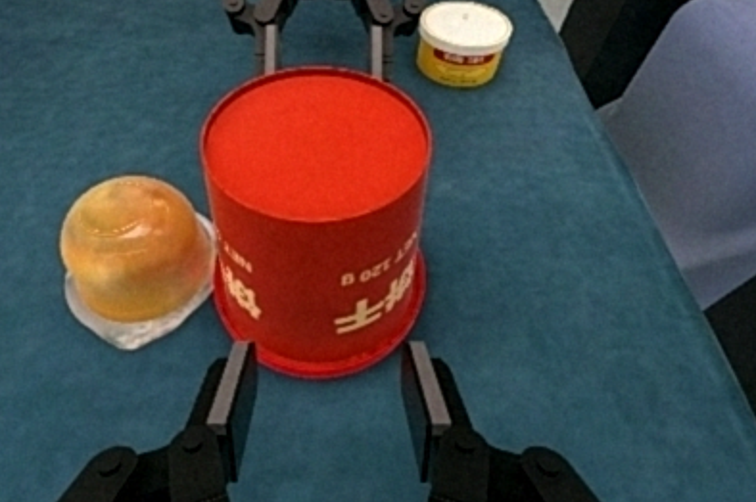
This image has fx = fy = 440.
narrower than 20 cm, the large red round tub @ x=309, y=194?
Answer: yep
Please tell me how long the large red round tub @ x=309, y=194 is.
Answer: 14.5 cm
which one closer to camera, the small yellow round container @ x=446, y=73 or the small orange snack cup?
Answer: the small orange snack cup
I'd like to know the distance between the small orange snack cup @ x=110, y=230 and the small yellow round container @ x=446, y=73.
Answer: 29.0 cm
